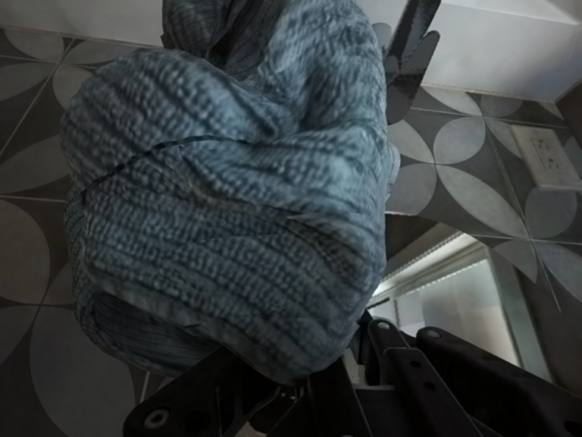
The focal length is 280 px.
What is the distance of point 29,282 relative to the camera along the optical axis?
274mm

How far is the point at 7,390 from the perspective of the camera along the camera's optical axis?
0.23 meters

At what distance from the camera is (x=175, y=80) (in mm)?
73

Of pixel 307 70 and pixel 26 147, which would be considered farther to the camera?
pixel 26 147

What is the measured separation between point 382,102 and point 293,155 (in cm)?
4.0

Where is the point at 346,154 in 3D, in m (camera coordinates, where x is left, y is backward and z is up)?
(-0.015, -0.074, 0.017)

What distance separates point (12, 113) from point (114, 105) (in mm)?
431

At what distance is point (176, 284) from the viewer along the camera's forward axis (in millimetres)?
83

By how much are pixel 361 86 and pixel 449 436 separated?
9.4cm

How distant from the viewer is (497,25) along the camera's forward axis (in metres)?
0.40

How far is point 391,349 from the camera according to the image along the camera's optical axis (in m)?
0.09

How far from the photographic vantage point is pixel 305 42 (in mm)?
91

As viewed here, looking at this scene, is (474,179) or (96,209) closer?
(96,209)

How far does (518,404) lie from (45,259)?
14.91 inches

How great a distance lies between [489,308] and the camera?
0.30 metres

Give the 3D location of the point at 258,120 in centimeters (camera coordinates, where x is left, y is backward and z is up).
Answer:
(0.9, -8.2, 2.9)

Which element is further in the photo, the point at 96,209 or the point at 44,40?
the point at 44,40
